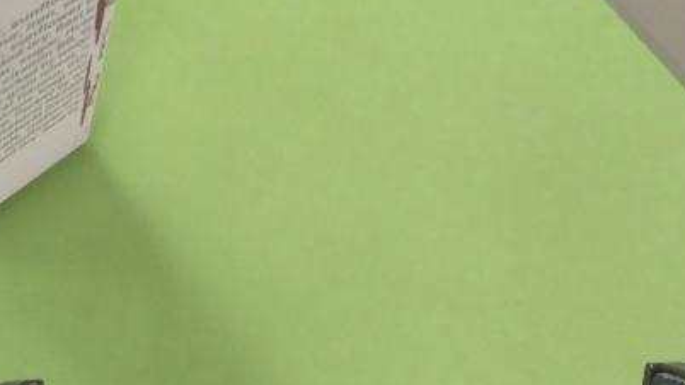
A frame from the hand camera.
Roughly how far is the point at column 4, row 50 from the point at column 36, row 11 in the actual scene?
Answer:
1.4 cm
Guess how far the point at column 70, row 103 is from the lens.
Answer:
27.2 cm
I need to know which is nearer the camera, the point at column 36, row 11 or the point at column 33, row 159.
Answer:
The point at column 36, row 11
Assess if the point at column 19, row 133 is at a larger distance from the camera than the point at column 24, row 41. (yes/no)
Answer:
Yes
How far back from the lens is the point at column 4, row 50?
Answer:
20.6 cm
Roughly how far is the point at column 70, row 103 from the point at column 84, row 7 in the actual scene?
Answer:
5.7 cm
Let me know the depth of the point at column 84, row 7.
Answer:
22.5 cm
